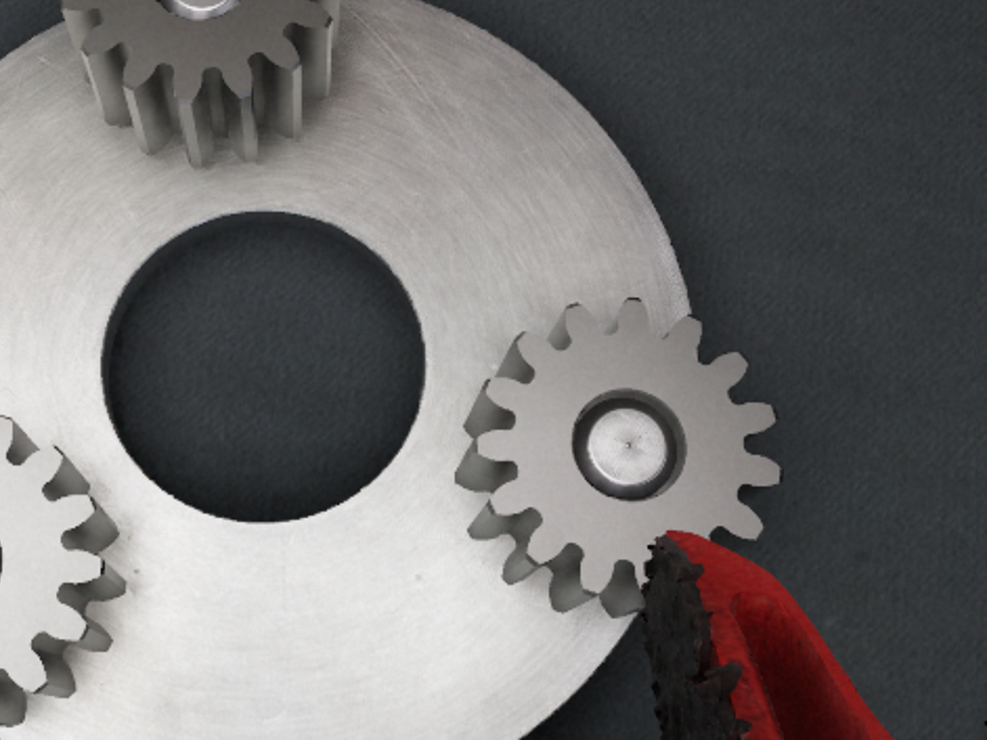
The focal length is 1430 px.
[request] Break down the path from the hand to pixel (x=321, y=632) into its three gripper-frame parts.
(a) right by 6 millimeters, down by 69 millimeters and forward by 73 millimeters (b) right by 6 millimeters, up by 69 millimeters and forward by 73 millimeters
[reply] (a)
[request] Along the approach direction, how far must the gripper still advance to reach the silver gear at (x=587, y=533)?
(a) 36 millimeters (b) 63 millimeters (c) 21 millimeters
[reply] (b)
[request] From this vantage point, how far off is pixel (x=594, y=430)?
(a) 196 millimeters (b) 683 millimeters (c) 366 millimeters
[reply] (a)
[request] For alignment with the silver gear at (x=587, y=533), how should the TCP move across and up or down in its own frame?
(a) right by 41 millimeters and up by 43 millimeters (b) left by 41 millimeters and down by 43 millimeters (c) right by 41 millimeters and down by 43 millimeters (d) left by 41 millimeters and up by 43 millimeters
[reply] (c)
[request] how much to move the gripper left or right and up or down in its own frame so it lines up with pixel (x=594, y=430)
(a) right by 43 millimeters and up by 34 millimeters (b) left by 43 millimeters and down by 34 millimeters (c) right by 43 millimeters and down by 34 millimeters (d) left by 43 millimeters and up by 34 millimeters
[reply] (c)
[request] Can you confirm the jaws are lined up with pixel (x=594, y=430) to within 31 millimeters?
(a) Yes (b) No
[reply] (b)
